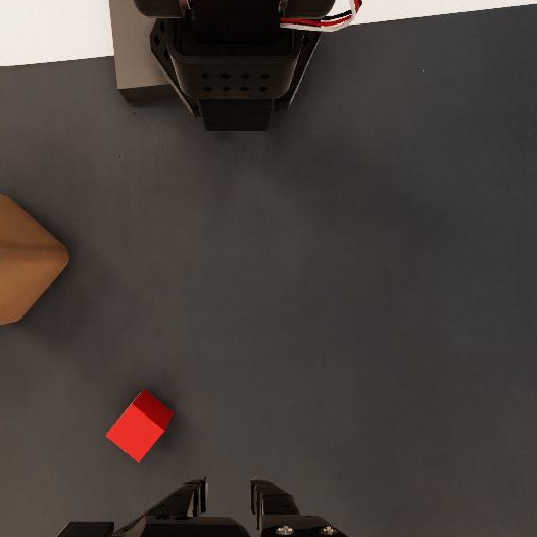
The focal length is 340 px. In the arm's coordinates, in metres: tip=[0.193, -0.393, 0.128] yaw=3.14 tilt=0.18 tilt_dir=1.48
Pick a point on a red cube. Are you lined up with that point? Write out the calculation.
Red cube: pixel (142, 432)
Where the gripper would land: (238, 394)
Gap right in the image ≈ -0.066 m
Gap up in the image ≈ -0.015 m
Image right, in the arm's axes = (cos(yaw), sin(yaw)) = (cos(3.14), sin(3.14)) = (-1.000, 0.002)
Image up, in the arm's axes = (-sin(yaw), cos(yaw)) = (-0.002, -1.000)
Move = gap right * image right + gap up * image up = -0.066 * (-1.000, 0.002) + (-0.015) * (-0.002, -1.000) = (0.066, 0.015) m
Target = tip + move = (0.193, -0.393) + (0.066, 0.015) = (0.259, -0.378) m
Length of the move = sqrt(0.066^2 + 0.015^2) = 0.068 m
Lined up (within 0.02 m)? 0.068 >= 0.02, so no
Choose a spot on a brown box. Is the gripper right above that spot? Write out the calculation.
Brown box: pixel (26, 251)
Where the gripper would land: (238, 394)
Gap right in the image ≈ -0.128 m
Gap up in the image ≈ 0.108 m
Image right, in the arm's axes = (cos(yaw), sin(yaw)) = (cos(3.14), sin(3.14)) = (-1.000, 0.002)
Image up, in the arm's axes = (-sin(yaw), cos(yaw)) = (-0.002, -1.000)
Move = gap right * image right + gap up * image up = -0.128 * (-1.000, 0.002) + 0.108 * (-0.002, -1.000) = (0.128, -0.108) m
Target = tip + move = (0.193, -0.393) + (0.128, -0.108) = (0.321, -0.501) m
Length of the move = sqrt(0.128^2 + (-0.108)^2) = 0.167 m
Lined up (within 0.02 m)? 0.167 >= 0.02, so no
